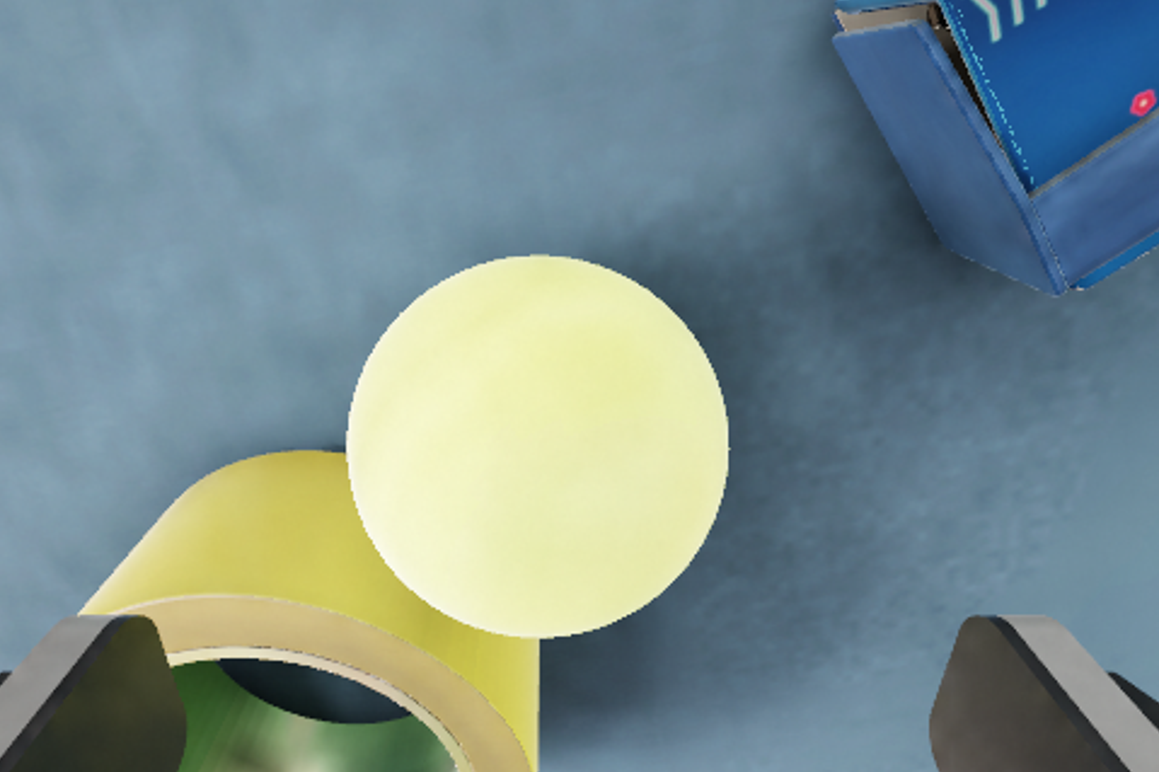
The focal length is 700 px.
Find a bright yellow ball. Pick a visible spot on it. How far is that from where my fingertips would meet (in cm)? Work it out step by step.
Where the fingertips would meet: pixel (558, 634), depth: about 8.2 cm
Bright yellow ball: pixel (548, 473), depth: about 9.1 cm
Forward = object depth - fingertip depth = 9.1 - 8.2 = 0.9 cm
Right of the fingertips: about -0.1 cm
Down from the fingertips: about -1.8 cm
Distance = sqrt(forward^2 + right^2 + down^2) = sqrt(0.9^2 + (-0.1)^2 + (-1.8)^2) = 2.0 cm
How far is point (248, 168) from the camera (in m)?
0.13
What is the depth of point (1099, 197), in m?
0.10
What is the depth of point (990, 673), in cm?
6.9
